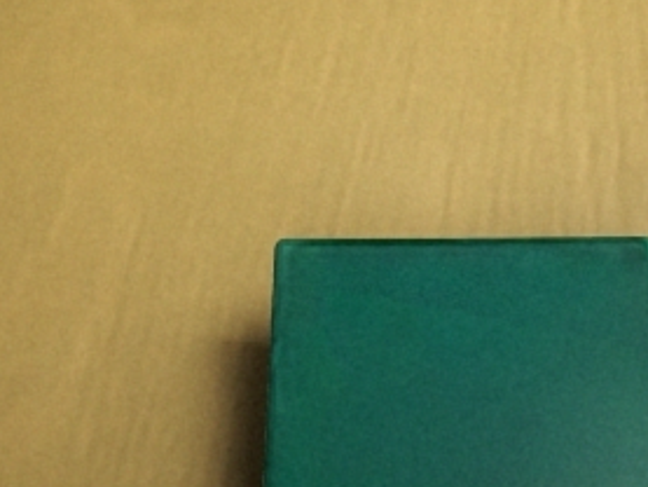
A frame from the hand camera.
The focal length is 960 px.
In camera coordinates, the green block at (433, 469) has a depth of 0.115 m.
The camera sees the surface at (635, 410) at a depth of 0.115 m.
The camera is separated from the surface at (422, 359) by 0.120 m.
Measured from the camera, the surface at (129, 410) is 0.174 m away.
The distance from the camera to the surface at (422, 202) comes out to 0.182 m.
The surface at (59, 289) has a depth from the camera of 0.184 m.
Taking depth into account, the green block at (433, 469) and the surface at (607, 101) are 0.098 m apart.
